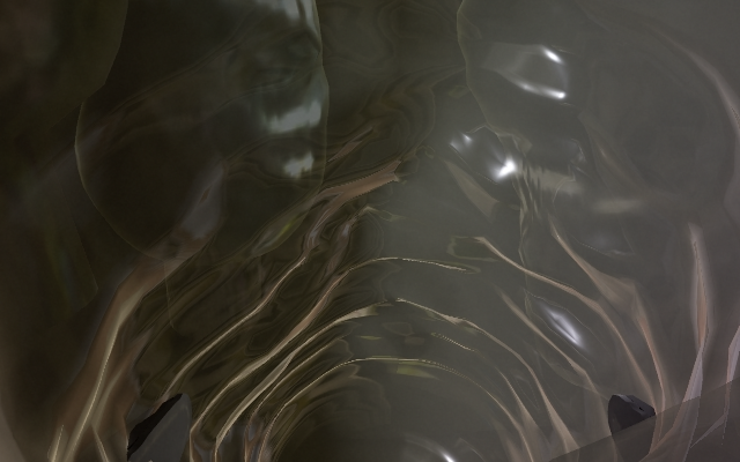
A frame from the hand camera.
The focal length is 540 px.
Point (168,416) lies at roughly 8.2 centimetres from the camera.
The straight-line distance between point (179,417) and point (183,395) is 0.3 centimetres.
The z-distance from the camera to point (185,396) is 8.9 centimetres.
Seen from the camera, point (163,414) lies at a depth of 8.1 centimetres.
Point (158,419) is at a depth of 7.9 centimetres.
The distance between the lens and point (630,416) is 8.4 centimetres.
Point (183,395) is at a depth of 8.8 centimetres.
